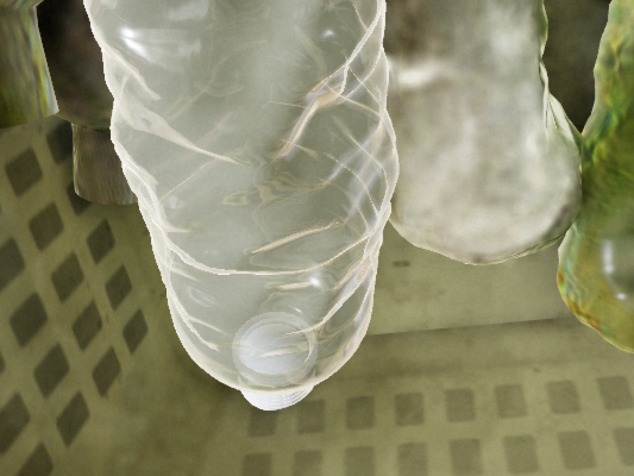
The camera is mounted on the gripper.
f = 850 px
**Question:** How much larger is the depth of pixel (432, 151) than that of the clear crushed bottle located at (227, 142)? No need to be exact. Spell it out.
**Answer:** Six centimetres

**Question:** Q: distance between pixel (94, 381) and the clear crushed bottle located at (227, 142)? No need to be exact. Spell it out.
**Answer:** Fourteen centimetres

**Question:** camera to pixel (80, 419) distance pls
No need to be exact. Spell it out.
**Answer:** Twenty-eight centimetres

